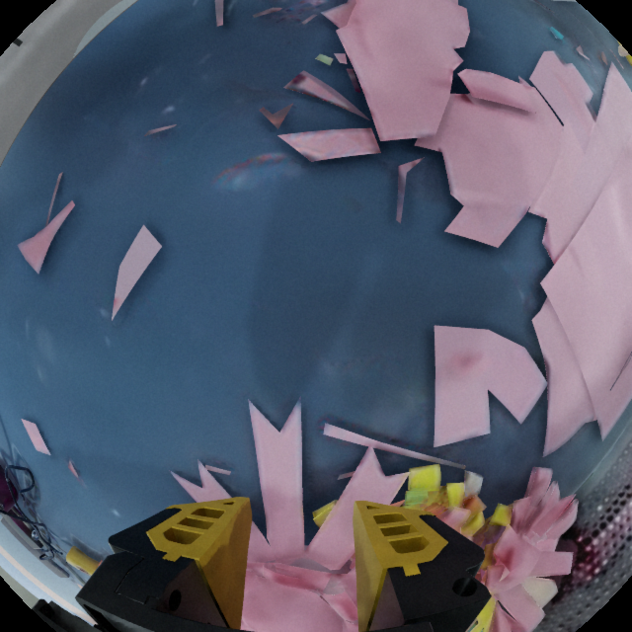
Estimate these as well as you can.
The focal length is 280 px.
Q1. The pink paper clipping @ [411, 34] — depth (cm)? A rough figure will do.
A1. 8

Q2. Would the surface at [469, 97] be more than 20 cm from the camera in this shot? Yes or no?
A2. no

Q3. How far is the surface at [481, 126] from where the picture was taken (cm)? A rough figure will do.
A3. 10

